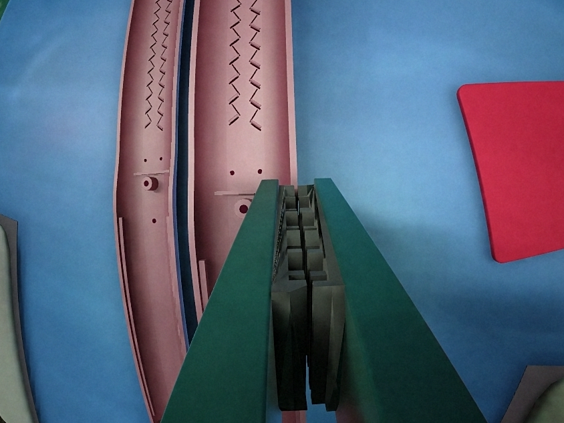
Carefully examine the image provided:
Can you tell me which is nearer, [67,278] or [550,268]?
[550,268]

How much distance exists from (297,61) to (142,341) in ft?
0.438

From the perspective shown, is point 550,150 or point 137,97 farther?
point 137,97

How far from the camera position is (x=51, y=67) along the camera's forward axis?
14.3cm

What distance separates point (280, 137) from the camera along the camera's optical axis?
8.8 centimetres

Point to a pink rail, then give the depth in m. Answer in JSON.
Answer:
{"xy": [137, 264], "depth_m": 0.128}

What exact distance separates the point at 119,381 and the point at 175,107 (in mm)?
135

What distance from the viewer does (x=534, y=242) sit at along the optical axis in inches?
3.97

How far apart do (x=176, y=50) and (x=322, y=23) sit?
60 millimetres

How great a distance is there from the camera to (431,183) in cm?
11.2

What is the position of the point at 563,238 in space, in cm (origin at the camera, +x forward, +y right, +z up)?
(9.8, 11.3, -1.3)

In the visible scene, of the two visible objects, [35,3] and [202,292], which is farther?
[35,3]

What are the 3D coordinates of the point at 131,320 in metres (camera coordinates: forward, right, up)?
(0.124, -0.064, -0.046)

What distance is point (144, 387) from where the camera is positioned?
0.124 metres

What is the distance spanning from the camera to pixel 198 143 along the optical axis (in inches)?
3.44

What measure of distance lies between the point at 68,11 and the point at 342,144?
178mm

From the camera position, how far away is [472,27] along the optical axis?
0.347ft

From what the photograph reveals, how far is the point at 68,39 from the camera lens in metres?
0.141
